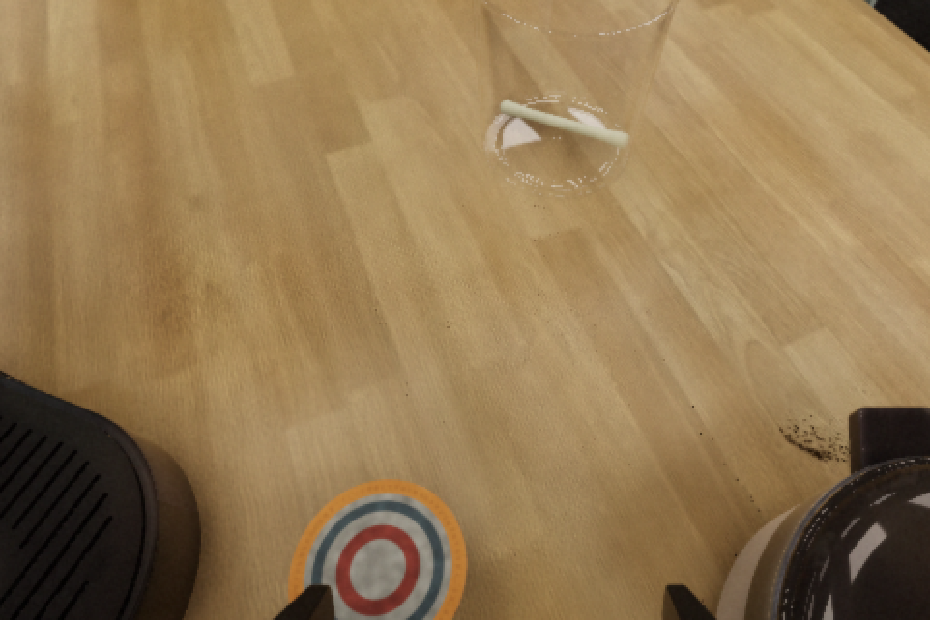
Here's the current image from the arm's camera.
gripper lateral delta to the clear container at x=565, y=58 (cm): right by 2
fingertip offset to the drip tray at x=153, y=607 (cm): left by 11, down by 4 and forward by 4
the clear container approach depth from the gripper tips (cm): 14
tool-frame move to the surface at x=801, y=103 (cm): right by 18, up by 12 and forward by 27
the surface at x=399, y=107 left or right of hand: left
